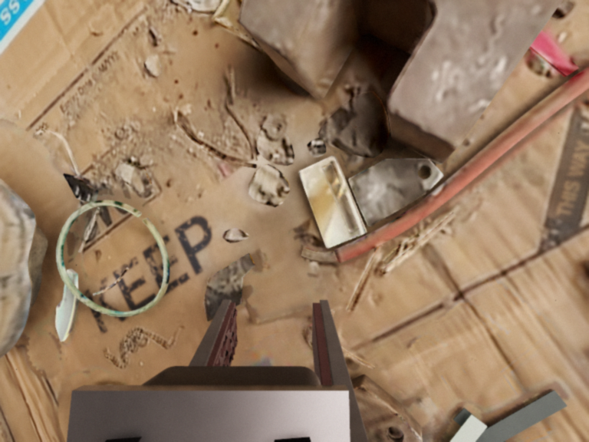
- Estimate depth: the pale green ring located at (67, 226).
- roughly 8.7 inches
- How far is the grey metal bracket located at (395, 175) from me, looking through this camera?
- roughly 6.8 inches
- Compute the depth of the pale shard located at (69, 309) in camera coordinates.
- roughly 9.5 inches
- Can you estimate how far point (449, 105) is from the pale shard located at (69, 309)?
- roughly 10.2 inches
